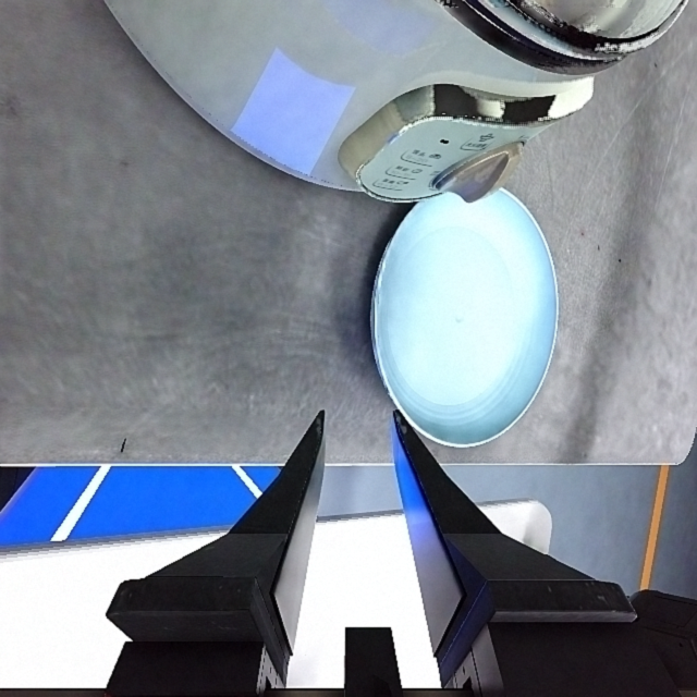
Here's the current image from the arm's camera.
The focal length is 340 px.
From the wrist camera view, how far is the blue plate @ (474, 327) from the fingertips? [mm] Roughly 183 mm.
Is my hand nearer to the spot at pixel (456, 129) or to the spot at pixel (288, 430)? The spot at pixel (288, 430).
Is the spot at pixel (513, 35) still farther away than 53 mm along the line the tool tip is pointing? Nope.
